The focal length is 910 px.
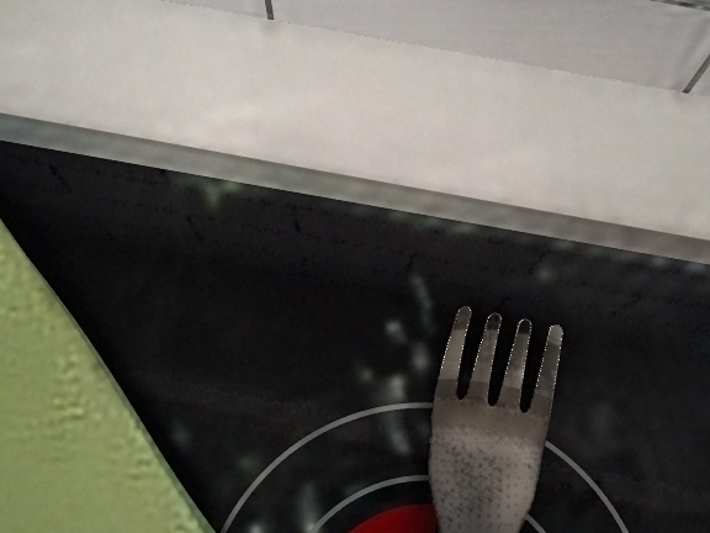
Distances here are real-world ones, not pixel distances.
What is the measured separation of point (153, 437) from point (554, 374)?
8.4cm

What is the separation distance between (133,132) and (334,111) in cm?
4.6

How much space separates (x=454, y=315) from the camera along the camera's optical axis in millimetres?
195

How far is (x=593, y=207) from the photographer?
0.21m

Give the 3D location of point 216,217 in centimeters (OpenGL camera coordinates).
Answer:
(-3.0, 1.1, -19.9)

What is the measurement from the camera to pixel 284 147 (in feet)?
0.68

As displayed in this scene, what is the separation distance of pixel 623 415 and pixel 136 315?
0.344ft

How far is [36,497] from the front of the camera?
6.97 inches

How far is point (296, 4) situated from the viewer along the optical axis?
0.21 meters

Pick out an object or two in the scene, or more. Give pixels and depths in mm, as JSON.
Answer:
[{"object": "utensil", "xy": [475, 487], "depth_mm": 182}]

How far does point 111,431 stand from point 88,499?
1.3cm

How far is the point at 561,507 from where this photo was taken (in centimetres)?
18.5

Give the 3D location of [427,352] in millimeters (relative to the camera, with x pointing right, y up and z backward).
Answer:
(15, -18, -193)

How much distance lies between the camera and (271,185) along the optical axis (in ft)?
0.66

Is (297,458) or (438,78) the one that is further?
(438,78)

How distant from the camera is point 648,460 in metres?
0.19

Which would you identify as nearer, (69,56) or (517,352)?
(517,352)
